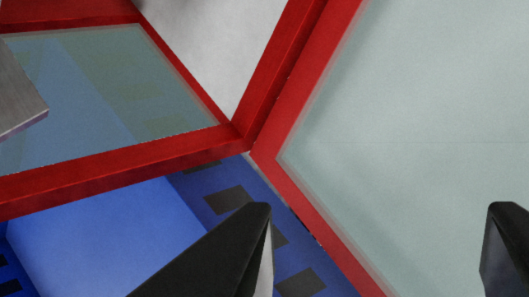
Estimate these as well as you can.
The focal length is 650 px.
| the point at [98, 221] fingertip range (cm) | 27 |
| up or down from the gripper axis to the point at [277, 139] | down |
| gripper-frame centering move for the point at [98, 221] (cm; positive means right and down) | -12, 15 |
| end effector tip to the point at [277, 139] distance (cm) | 12 |
